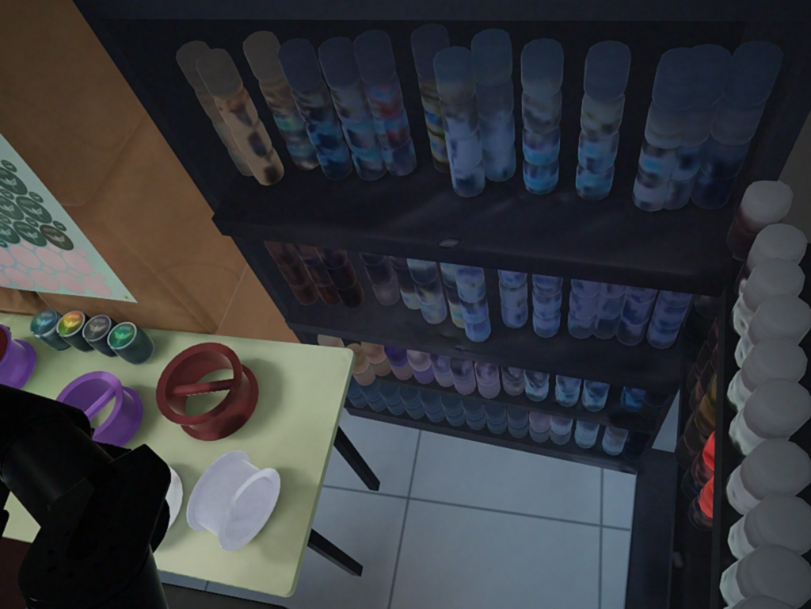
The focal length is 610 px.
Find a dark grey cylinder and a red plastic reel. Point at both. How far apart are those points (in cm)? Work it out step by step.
Dark grey cylinder: at (132, 344), depth ≈ 106.9 cm
Red plastic reel: at (183, 384), depth ≈ 103.9 cm
Offset in the image plane ≈ 12.0 cm
Depth offset = 106.9 - 103.9 = 3.0 cm
Straight-line distance = √(offset in the image plane² + depth offset²) = √(12.0² + 3.0²) = 12.4 cm
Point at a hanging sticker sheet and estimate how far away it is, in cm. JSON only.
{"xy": [55, 265], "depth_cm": 92.5}
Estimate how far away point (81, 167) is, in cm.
83.8
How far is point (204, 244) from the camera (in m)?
1.067
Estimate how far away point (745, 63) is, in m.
0.677
